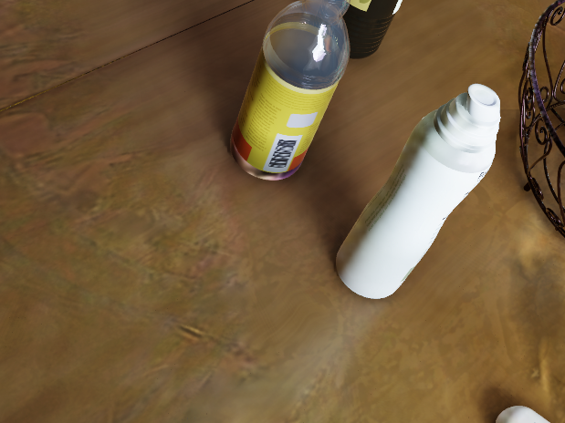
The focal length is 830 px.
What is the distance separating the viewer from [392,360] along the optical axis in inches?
23.62

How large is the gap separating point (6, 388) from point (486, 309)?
355mm

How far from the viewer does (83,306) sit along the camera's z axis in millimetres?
559

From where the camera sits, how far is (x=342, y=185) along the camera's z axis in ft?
2.224

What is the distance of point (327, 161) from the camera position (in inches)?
27.07

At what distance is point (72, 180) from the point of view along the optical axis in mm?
611

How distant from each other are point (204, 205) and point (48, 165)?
117mm

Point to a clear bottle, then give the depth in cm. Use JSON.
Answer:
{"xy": [305, 87], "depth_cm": 57.0}

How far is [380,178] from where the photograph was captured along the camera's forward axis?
2.275 ft

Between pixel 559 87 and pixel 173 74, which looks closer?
pixel 173 74

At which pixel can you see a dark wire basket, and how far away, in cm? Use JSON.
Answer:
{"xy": [539, 28], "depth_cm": 70.2}

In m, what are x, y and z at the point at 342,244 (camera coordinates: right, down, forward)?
(0.045, 0.025, 0.624)

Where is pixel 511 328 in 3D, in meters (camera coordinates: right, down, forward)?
(0.178, 0.091, 0.644)

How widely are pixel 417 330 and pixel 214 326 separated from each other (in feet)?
0.504

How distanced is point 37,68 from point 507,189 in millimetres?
408

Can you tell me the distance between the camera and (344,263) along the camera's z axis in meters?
0.614

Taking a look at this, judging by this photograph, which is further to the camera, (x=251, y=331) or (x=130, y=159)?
(x=130, y=159)

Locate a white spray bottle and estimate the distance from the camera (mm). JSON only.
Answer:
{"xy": [428, 178], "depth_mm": 505}

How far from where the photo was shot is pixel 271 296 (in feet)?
1.976

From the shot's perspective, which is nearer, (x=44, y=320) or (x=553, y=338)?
(x=44, y=320)
